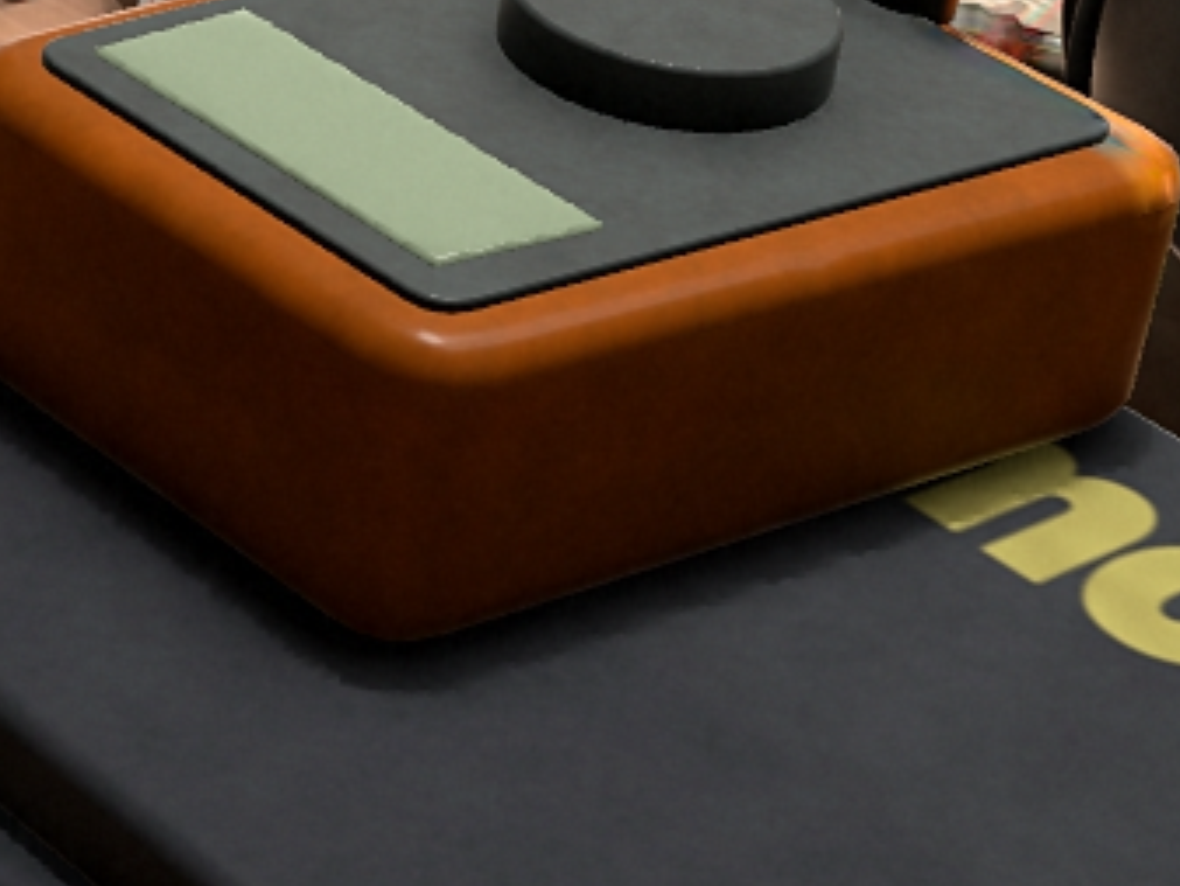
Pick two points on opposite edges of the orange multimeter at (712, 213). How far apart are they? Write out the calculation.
Physical size ≈ 8.6 cm
Endpoints: (14, 389), (1116, 112)
Apparent size = sqrt((1116 - 14)^2 + (389 - 112)^2) = 1136 px
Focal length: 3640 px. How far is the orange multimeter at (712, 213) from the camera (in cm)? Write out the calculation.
Distance = focal length * physical size / apparent size = 3640 * 8.6 / 1136 = 27.6 cm
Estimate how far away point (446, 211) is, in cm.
24.8
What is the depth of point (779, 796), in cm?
23.9
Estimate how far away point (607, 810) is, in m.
0.234
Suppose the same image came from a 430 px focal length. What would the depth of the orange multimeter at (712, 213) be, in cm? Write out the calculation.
Distance = focal length * physical size / apparent size = 430 * 8.6 / 1136 = 3.3 cm
